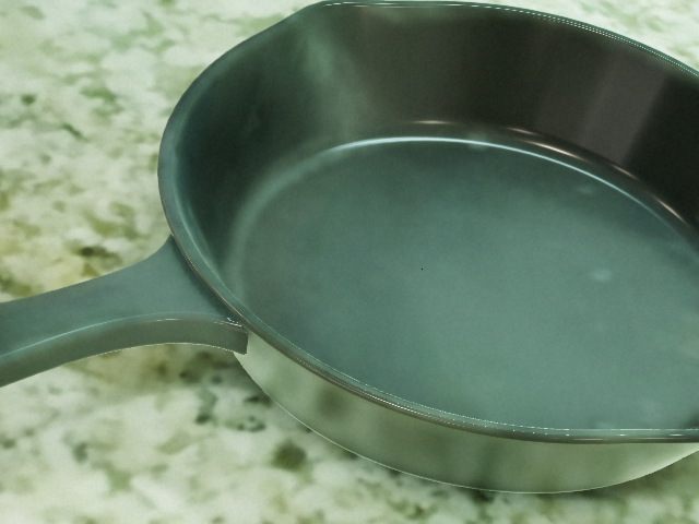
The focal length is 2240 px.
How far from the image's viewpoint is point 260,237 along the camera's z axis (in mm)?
535

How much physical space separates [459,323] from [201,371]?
0.205 ft

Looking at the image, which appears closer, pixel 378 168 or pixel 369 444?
pixel 369 444

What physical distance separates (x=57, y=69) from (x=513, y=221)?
127 mm

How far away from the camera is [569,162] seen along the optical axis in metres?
0.574

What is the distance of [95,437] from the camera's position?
0.481 metres

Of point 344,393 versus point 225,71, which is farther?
point 225,71

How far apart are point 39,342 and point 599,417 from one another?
0.129m

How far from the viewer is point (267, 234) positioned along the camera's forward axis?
21.10 inches

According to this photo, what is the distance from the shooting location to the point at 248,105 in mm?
545

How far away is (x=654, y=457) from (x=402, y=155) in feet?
0.430

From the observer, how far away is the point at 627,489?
1.613 feet

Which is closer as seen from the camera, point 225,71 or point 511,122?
point 225,71

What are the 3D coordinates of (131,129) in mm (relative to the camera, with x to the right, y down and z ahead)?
(-55, -34, 568)

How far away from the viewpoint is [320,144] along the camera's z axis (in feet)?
1.849

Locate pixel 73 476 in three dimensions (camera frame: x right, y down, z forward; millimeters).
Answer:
(-58, 45, 472)

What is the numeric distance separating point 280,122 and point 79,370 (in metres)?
0.092

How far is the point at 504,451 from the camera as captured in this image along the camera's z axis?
460 millimetres

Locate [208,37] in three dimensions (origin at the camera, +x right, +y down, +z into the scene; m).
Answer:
(-0.038, -0.061, 0.604)

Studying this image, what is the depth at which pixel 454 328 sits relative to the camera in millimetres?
519

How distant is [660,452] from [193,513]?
0.321 feet

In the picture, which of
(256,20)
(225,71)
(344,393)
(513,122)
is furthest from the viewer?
(256,20)

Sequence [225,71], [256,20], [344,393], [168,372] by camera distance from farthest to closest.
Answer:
[256,20]
[225,71]
[168,372]
[344,393]
